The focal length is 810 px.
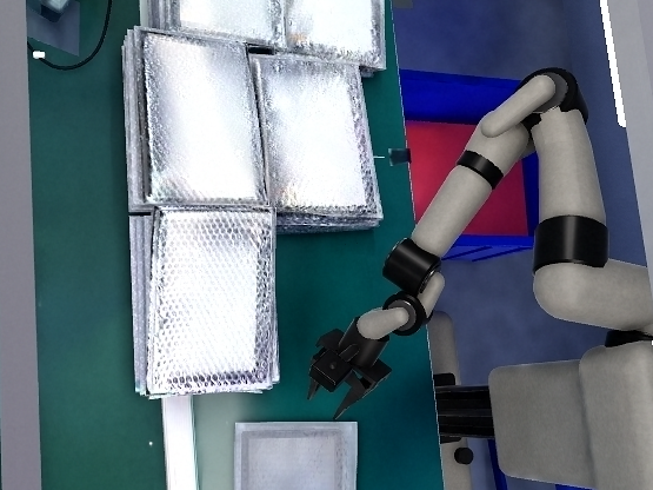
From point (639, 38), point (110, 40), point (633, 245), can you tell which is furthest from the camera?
point (633, 245)

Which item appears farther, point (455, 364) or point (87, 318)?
point (455, 364)

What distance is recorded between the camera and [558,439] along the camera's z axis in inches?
43.41

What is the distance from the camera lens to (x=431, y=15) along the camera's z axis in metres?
2.407

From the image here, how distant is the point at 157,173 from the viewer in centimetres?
120.0

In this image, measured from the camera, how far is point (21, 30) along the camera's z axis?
39.6cm

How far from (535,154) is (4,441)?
1886mm

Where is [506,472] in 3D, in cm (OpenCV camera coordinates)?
(27.7, 35.1, 124.4)

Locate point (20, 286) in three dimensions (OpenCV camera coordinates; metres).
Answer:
(-0.140, 0.019, 0.375)

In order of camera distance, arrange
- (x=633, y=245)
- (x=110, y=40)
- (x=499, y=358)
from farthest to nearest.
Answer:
1. (x=633, y=245)
2. (x=499, y=358)
3. (x=110, y=40)

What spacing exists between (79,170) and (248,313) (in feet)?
1.143

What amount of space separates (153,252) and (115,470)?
1.075ft

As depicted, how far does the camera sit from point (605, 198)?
2484 mm

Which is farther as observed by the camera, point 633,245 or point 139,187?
point 633,245

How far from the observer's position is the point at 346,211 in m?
1.309

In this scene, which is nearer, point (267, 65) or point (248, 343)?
point (248, 343)

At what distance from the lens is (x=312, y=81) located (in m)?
1.337

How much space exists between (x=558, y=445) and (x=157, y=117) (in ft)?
2.442

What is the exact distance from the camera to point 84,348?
121.7 centimetres

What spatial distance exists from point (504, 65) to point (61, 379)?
173.1 centimetres

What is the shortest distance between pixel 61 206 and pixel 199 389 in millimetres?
352

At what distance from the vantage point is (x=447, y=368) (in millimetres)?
1994

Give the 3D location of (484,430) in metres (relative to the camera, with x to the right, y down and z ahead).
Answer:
(0.298, 0.350, 1.528)
